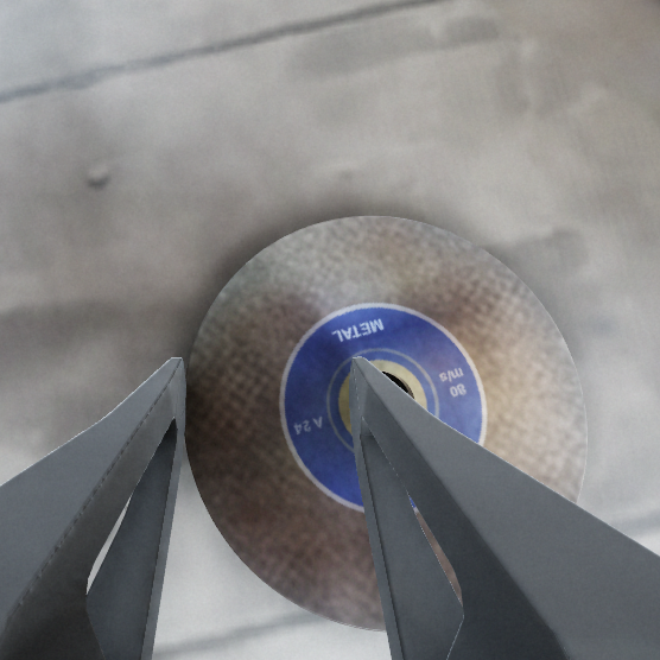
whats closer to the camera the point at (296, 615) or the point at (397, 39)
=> Between the point at (296, 615) and the point at (397, 39), the one closer to the camera is the point at (296, 615).
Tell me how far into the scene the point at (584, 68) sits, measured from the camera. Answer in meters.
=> From where the picture was taken, the point at (584, 68) is about 0.161 meters away.
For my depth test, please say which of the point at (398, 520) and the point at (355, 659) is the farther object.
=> In terms of distance to the camera, between the point at (398, 520) and the point at (355, 659) the larger belongs to the point at (355, 659).
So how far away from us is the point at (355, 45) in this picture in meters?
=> Along the camera's viewing axis, the point at (355, 45) is 0.150 meters out.
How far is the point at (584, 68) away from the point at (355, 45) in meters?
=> Measured point to point, the point at (584, 68) and the point at (355, 45) are 0.074 meters apart.
